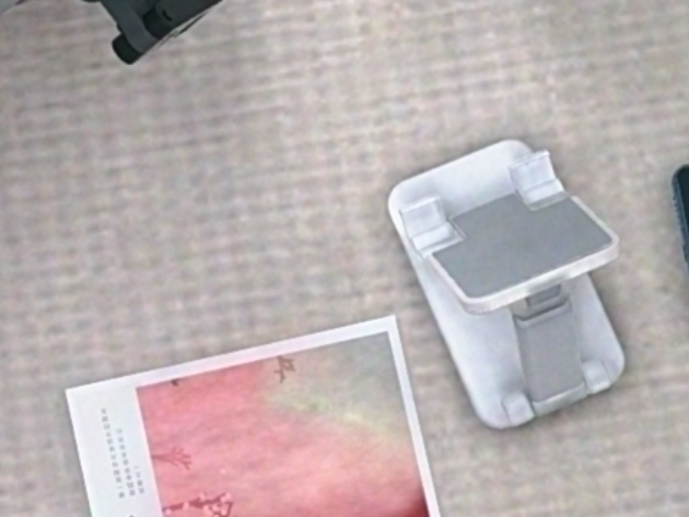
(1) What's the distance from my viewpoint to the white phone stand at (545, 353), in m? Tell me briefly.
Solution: The z-distance from the camera to the white phone stand at (545, 353) is 1.24 meters.
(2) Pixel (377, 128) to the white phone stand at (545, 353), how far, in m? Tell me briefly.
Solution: Taking depth into account, pixel (377, 128) and the white phone stand at (545, 353) are 0.13 meters apart.
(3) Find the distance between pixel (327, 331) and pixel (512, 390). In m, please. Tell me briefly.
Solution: The Euclidean distance from pixel (327, 331) to pixel (512, 390) measures 0.08 meters.
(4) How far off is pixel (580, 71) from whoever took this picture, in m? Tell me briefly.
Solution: Along the camera's viewing axis, pixel (580, 71) is 1.32 meters out.
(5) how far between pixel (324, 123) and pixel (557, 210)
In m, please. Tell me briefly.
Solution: The straight-line distance between pixel (324, 123) and pixel (557, 210) is 0.12 meters.
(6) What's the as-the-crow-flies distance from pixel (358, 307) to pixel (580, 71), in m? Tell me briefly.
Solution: Going straight from pixel (358, 307) to pixel (580, 71) covers 0.14 meters.
